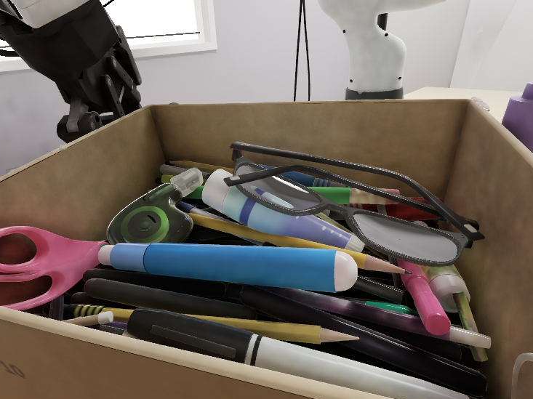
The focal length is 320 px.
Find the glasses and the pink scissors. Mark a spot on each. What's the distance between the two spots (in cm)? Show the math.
Glasses: at (436, 254), depth ≈ 15.8 cm
Pink scissors: at (56, 264), depth ≈ 16.9 cm
Gap across the image ≈ 19.5 cm
Depth gap = 16.9 - 15.8 = 1.1 cm
Distance = sqrt(gap across the image^2 + depth gap^2) = sqrt(19.5^2 + 1.1^2) = 19.5 cm
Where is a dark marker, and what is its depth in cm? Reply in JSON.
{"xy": [259, 298], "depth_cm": 14.3}
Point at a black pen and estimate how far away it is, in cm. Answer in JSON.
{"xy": [393, 293], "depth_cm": 14.2}
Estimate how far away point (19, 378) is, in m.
0.103
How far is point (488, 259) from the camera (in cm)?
14.3
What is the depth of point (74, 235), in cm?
19.7
